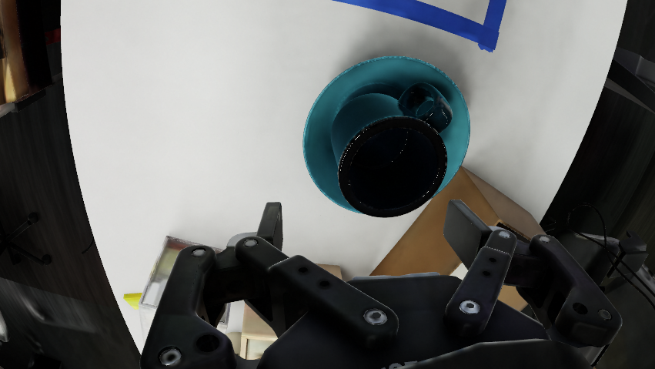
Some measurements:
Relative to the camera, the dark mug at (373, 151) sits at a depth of three hundred fifty-five millimetres.
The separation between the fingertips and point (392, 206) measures one hundred forty-seven millimetres.
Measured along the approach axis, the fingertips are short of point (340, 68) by two hundred one millimetres.
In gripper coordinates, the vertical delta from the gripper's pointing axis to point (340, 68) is seventy-three millimetres up.
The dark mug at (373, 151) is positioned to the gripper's right.
